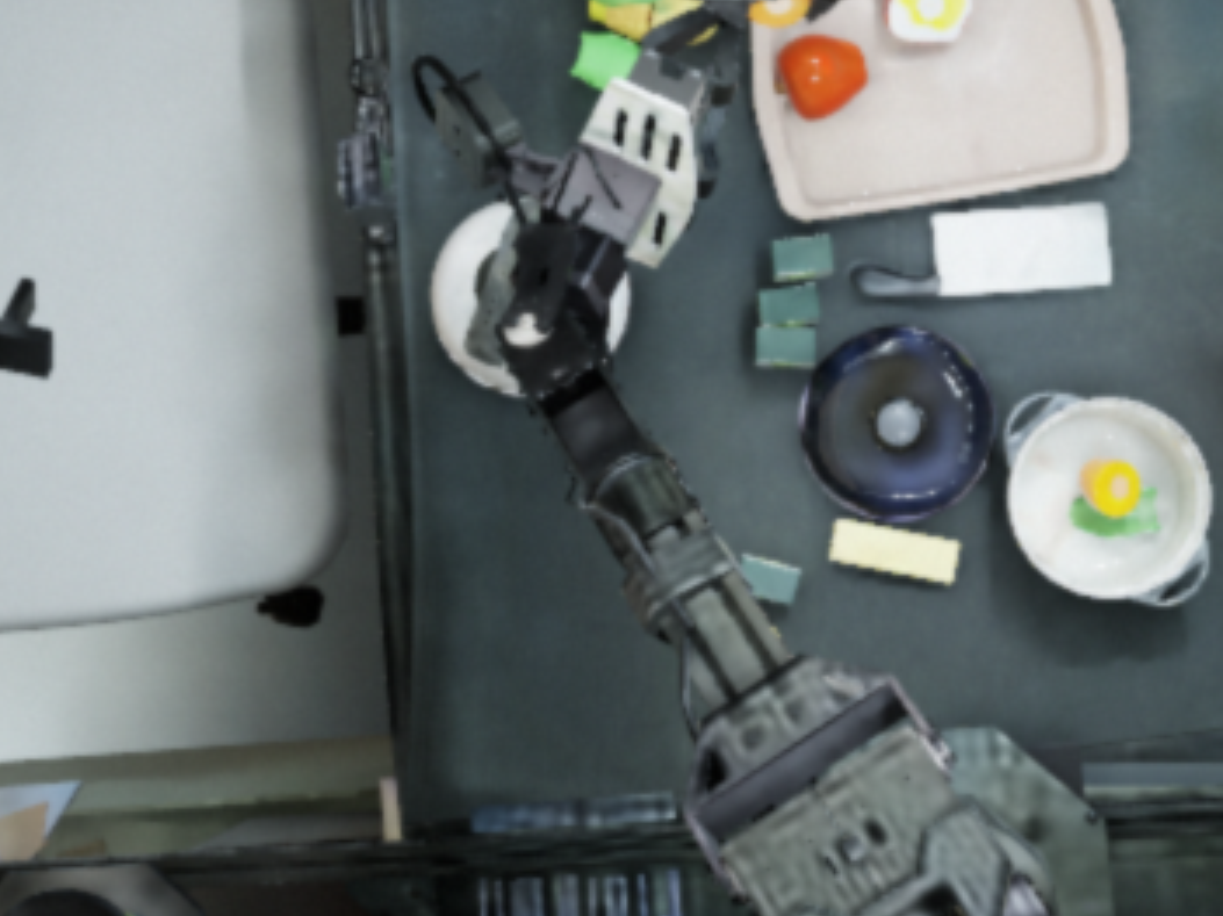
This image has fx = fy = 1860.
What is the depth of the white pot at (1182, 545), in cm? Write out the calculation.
Real size ~ 11.9 cm
Edges: (1006, 499), (1208, 499)
Size in pixels = 1208 - 1006 = 202 px
Depth = focal length * real size / size in pixels = 1860 * 11.9 / 202 = 109.6 cm
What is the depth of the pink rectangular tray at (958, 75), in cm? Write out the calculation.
Real size ~ 22.5 cm
Edges: (756, 109), (1121, 48)
Size in pixels = sqrt((1121 - 756)**2 + (109 - 48)**2) = 370 px
Depth = focal length * real size / size in pixels = 1860 * 22.5 / 370 = 113.1 cm
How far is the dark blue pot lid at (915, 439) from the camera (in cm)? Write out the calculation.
Real size ~ 12.0 cm
Edges: (829, 353), (968, 492)
Size in pixels = sqrt((968 - 829)**2 + (492 - 353)**2) = 197 px
Depth = focal length * real size / size in pixels = 1860 * 12.0 / 197 = 113.3 cm
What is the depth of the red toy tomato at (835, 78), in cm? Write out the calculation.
Real size ~ 5.4 cm
Edges: (781, 78), (866, 78)
Size in pixels = 866 - 781 = 85 px
Depth = focal length * real size / size in pixels = 1860 * 5.4 / 85 = 118.2 cm
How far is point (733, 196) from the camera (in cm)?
117.1
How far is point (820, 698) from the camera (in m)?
0.743
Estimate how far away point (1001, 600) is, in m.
1.151
